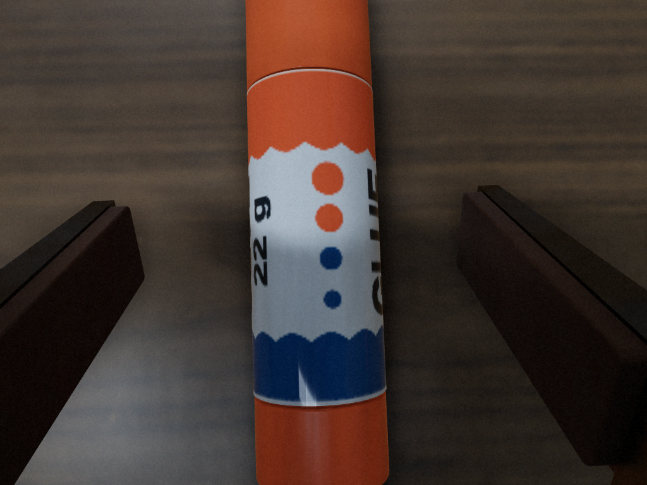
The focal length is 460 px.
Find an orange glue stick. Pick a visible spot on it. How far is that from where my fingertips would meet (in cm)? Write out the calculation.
Where the fingertips would meet: pixel (299, 236), depth: about 8.6 cm
Orange glue stick: pixel (293, 328), depth: about 8.5 cm
Forward = object depth - fingertip depth = 8.5 - 8.6 = -0.1 cm
Right of the fingertips: about -0.1 cm
Down from the fingertips: about 1.7 cm
Straight-line distance = sqrt(forward^2 + right^2 + down^2) = sqrt((-0.1)^2 + (-0.1)^2 + 1.7^2) = 1.7 cm
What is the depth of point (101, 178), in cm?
11.4
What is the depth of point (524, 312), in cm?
6.1
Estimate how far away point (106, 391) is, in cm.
11.0
